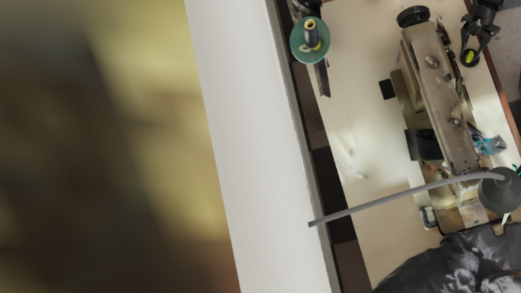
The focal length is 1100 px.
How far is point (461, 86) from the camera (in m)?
2.99
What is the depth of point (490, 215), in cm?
285.0
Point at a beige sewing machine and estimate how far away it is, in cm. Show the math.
Location: (419, 63)
Opposite edges: (402, 112), (464, 92)
Size in the image = √((464 − 402)² + (112 − 92)²) = 65 px
Actual size ≈ 17.9 cm
Distance from the camera = focal length × actual size / size in the image = 1100 × 17.9 / 65 = 302.9 cm
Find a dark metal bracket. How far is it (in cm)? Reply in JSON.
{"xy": [321, 82], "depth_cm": 295.0}
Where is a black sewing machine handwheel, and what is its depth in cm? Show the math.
Location: (409, 16)
Opposite edges: (396, 20), (429, 10)
Size in the image = √((429 − 396)² + (20 − 10)²) = 34 px
Actual size ≈ 8.8 cm
Distance from the camera = focal length × actual size / size in the image = 1100 × 8.8 / 34 = 284.7 cm
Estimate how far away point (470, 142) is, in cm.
269.3
